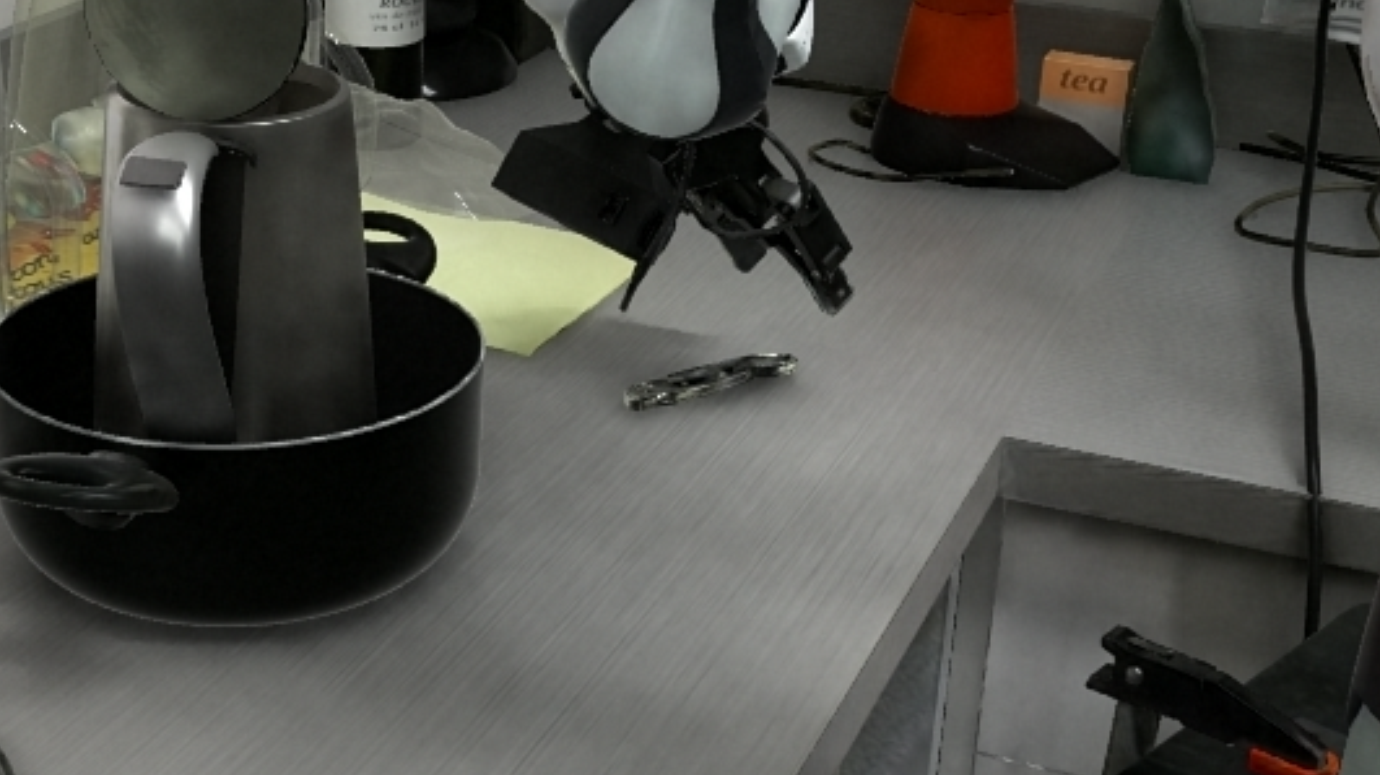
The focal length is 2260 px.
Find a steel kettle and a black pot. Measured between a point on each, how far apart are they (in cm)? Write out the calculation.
Steel kettle: pixel (217, 24), depth: about 100.5 cm
Black pot: pixel (211, 511), depth: about 101.3 cm
Gap in the image plane: about 21.6 cm
Depth gap = 101.3 - 100.5 = 0.8 cm
Straight-line distance = sqrt(gap in the image plane^2 + depth gap^2) = sqrt(21.6^2 + 0.8^2) = 21.6 cm
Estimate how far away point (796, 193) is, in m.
1.217
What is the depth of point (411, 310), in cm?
120.0
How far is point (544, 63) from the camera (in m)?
1.982
